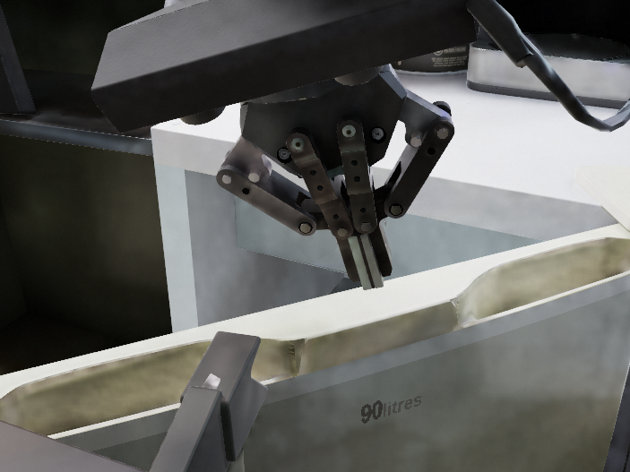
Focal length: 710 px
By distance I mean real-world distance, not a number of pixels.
The distance separating point (535, 444) and point (50, 266) is roughly 144.1 cm.
Point (290, 321) has a depth from the camera of 41.1 cm.
Seen from the camera, point (535, 444) lies at a depth of 53.6 cm.
Of the two, point (316, 350) and point (359, 78), the one nearest the camera is point (359, 78).
As the crow flies, point (316, 350) to point (290, 321) is 2.4 cm.
Of the two, point (272, 26) and point (61, 107), the one nearest the camera is point (272, 26).
The distance of point (61, 107) from point (272, 26) is about 105.6 cm.
In this image, the depth of point (50, 266) is roughly 172.4 cm.
